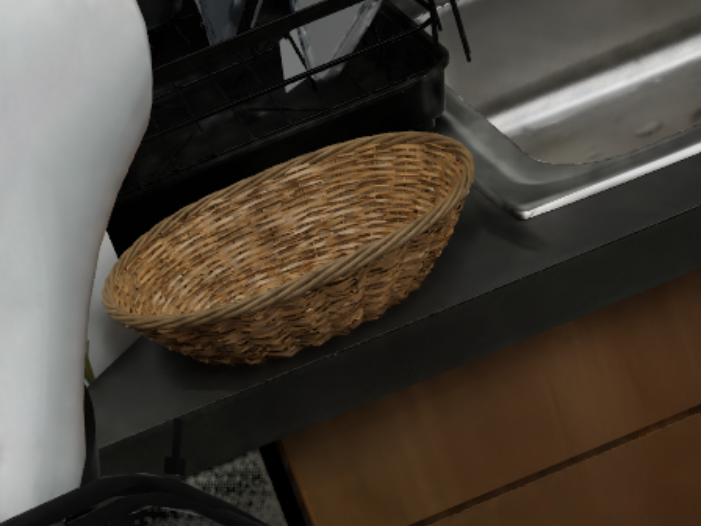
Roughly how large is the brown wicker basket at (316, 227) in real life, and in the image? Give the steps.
True size: about 20.8 cm
Edge pixels: (125, 326), (472, 183)
Size in pixels = sqrt((472 - 125)^2 + (326 - 183)^2) = 375 px
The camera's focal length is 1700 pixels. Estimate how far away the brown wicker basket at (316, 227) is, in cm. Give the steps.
Distance = focal length * true size / size in pixels = 1700 * 20.8 / 375 = 94.3 cm
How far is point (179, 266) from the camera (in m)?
1.02
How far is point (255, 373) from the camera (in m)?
0.96
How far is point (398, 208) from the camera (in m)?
1.02
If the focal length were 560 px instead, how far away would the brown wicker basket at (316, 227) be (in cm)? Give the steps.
Distance = focal length * true size / size in pixels = 560 * 20.8 / 375 = 31.1 cm
